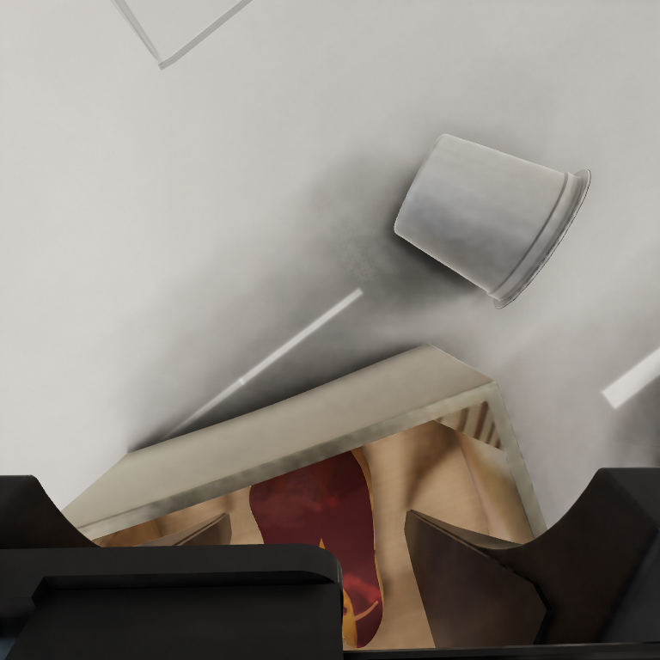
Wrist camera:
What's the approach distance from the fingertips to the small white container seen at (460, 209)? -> 1.7 centimeters
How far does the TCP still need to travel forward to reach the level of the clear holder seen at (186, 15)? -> 6.8 centimeters
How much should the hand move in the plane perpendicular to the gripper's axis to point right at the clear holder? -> 4.3 centimeters left; 17.2 centimeters up
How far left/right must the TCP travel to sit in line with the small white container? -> 4.4 centimeters right
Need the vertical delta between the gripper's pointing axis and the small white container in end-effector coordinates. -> 11.4 centimeters up
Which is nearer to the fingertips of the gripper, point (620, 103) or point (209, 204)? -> point (209, 204)
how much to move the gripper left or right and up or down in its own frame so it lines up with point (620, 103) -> 12.1 centimeters right; 14.5 centimeters up
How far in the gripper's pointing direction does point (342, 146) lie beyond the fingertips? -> 6.4 centimeters
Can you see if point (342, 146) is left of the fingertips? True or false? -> false
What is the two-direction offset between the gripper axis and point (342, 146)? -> 1.1 centimeters right; 13.0 centimeters up
